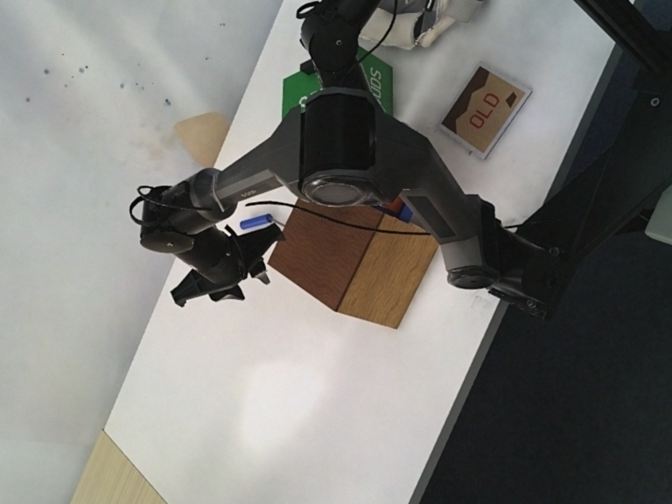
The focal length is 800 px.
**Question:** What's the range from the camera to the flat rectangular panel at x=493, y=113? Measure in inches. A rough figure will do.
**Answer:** 45 in

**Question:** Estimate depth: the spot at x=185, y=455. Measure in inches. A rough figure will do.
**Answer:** 57 in

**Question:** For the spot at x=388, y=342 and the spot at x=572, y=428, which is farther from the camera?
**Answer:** the spot at x=572, y=428

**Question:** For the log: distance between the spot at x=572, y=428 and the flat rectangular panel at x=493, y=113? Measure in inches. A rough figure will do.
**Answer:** 35 in

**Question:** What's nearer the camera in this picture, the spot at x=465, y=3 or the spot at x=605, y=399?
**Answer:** the spot at x=465, y=3

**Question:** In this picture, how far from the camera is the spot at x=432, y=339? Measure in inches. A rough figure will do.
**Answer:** 45 in

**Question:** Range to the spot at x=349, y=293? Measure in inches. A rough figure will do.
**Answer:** 43 in

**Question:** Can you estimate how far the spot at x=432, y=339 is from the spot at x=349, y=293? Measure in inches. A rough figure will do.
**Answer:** 6 in

